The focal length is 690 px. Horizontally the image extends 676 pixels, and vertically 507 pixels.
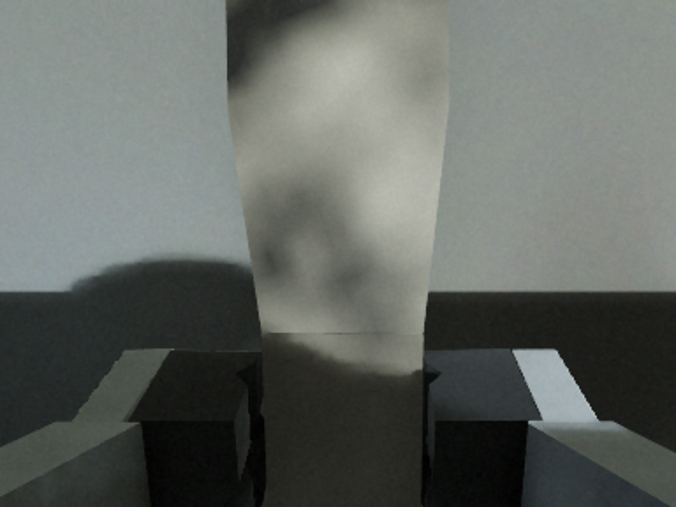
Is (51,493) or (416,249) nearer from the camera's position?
(51,493)

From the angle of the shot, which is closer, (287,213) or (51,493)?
(51,493)

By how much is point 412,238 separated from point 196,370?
0.03m

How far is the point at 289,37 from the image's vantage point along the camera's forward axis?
0.259 ft

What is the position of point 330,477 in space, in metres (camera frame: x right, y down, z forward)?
(-0.001, 0.024, 0.075)

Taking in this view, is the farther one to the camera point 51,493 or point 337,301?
point 337,301

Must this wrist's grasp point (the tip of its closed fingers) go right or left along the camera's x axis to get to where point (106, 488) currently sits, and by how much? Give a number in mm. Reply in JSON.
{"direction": "left", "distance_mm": 20}

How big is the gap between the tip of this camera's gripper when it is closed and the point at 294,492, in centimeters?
1.2

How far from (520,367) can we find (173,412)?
3.4cm

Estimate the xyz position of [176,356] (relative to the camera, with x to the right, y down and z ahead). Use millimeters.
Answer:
(-17, 11, 73)

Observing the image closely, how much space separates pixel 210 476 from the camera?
63 mm

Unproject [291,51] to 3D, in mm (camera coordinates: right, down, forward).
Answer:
(-5, -23, 79)

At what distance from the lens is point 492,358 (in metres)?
0.07

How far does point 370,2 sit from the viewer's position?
7.7 centimetres

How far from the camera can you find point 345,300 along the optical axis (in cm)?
7.6

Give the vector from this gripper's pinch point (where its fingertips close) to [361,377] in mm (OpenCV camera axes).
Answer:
(2, -4, -7)

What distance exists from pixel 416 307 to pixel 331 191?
1.6cm

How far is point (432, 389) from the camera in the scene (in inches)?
2.60

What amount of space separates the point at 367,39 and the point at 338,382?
0.125 feet

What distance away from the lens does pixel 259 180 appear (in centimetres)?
7.9

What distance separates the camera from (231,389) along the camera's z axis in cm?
6.7

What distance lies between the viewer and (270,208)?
7.9 centimetres
